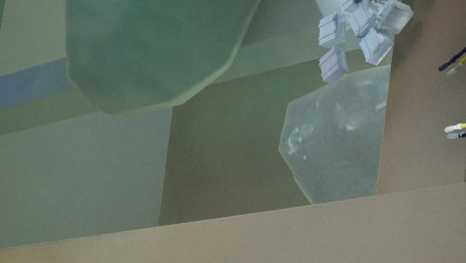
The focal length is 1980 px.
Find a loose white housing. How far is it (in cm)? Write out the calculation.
Location: (391, 21)
Endpoints: (383, 29), (402, 4)
Apparent span = sqrt((402 - 383)^2 + (29 - 4)^2) = 31 px
Real span: about 1.1 cm
Depth = focal length * real span / apparent span = 1980 * 1.1 / 31 = 70.3 cm
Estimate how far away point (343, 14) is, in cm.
69.6
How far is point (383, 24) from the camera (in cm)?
66.5
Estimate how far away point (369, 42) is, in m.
0.675
